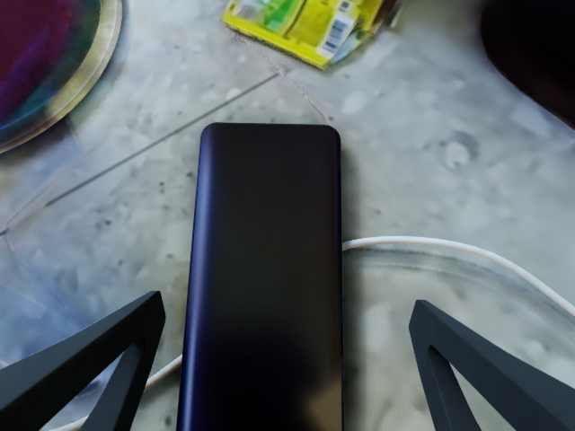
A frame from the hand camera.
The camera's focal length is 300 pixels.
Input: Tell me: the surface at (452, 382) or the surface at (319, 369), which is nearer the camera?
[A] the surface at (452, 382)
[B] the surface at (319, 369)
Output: A
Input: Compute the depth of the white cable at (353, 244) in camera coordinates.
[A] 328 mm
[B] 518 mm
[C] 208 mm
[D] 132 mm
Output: D
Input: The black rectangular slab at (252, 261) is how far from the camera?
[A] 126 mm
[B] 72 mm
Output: A
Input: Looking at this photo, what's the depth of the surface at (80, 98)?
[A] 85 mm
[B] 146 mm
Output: B
